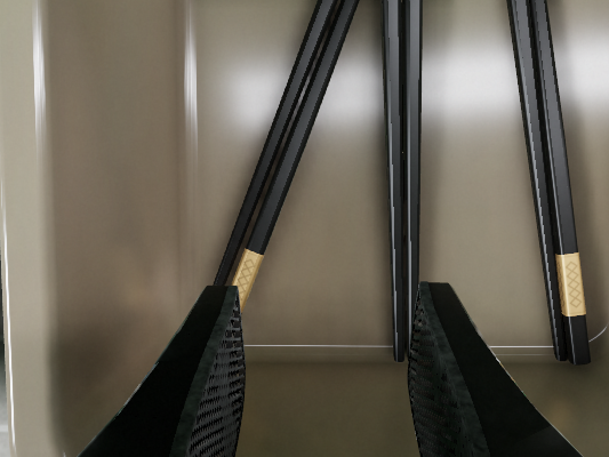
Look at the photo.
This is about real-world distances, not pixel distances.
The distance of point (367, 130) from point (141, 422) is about 18.6 cm.
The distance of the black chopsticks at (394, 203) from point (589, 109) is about 8.1 cm.
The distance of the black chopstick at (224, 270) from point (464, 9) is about 13.1 cm.
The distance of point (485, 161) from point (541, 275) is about 4.8 cm.
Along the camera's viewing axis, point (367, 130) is 26.1 cm out.
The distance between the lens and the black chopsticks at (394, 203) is 25.4 cm.
